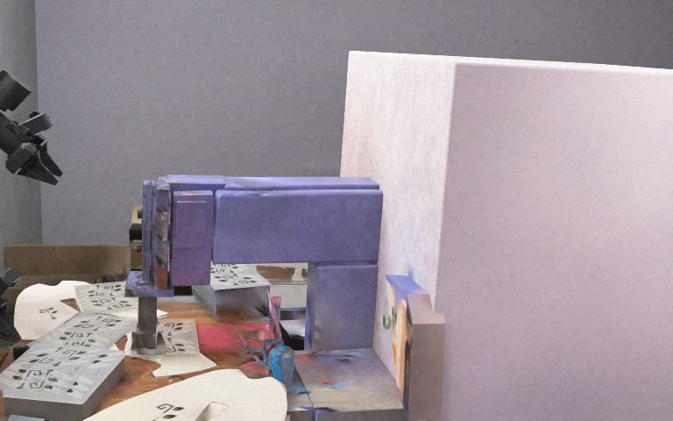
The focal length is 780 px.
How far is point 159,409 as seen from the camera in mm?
1311

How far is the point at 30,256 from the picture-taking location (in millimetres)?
3232

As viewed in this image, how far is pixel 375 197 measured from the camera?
1609 millimetres

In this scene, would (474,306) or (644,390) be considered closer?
(474,306)

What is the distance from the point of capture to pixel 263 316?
1.83m

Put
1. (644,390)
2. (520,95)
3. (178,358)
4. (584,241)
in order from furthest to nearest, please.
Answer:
(178,358) > (644,390) > (584,241) > (520,95)

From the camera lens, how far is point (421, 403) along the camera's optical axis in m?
1.34

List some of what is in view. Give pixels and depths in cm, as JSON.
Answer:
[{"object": "purple-blue press machine", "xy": [301, 215], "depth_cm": 158.0}]

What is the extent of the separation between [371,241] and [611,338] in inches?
19.85

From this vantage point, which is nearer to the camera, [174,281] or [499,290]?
[499,290]

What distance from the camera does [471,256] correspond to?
132.7 cm

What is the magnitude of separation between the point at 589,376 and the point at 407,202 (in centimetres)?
46.3

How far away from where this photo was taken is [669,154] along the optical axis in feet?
4.51

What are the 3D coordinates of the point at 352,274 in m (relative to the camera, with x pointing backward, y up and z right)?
(-1.632, -0.133, 0.034)

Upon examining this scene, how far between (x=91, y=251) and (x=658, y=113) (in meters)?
2.52

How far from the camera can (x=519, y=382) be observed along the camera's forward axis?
1.40 meters

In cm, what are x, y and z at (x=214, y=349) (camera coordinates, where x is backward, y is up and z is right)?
(-162.6, -28.9, -25.4)

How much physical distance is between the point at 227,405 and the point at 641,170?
0.83 meters
